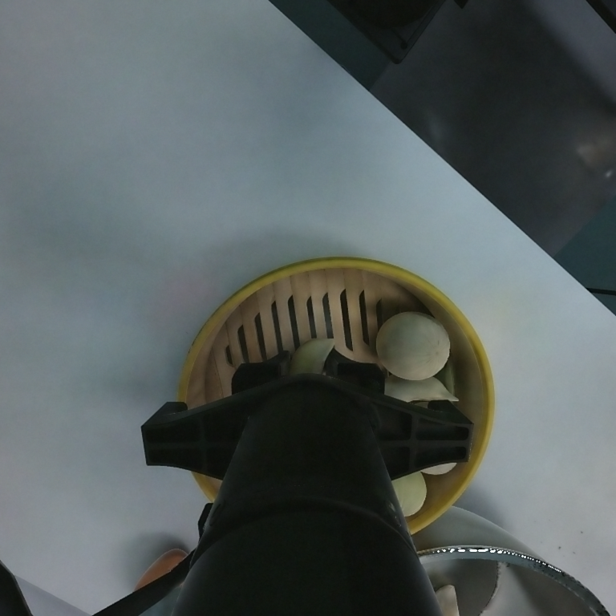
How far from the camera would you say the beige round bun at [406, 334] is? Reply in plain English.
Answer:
6.1 inches.
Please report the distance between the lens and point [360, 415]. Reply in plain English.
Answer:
Estimated at 3.6 inches.
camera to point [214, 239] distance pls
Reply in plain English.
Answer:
The camera is 8.0 inches from point [214, 239].
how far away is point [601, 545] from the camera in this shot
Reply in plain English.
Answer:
I'd say 10.1 inches.
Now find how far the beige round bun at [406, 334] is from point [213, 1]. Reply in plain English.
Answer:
roughly 11.1 inches
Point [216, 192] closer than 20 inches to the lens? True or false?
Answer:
True
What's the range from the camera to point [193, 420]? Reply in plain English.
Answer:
Somewhere near 4.2 inches.
